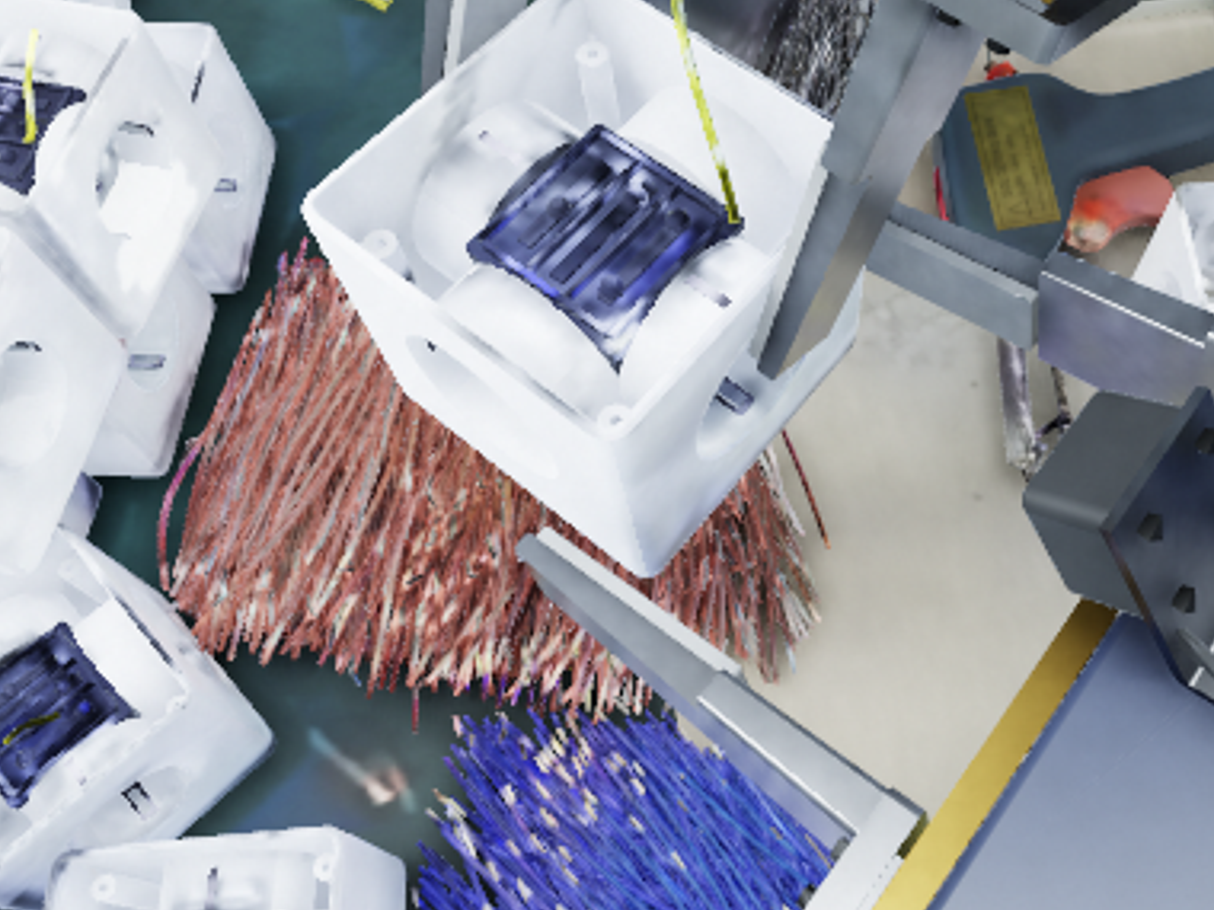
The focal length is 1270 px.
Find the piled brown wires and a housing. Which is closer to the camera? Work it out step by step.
Piled brown wires: at (273, 343), depth: about 46.3 cm
Housing: at (589, 177), depth: about 25.1 cm
Compare the depths: 25.1 < 46.3
Closer: housing
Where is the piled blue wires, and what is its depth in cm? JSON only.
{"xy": [729, 796], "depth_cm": 41.3}
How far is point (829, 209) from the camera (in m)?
0.208
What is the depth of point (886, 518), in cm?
46.7
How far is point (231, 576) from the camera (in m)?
0.427
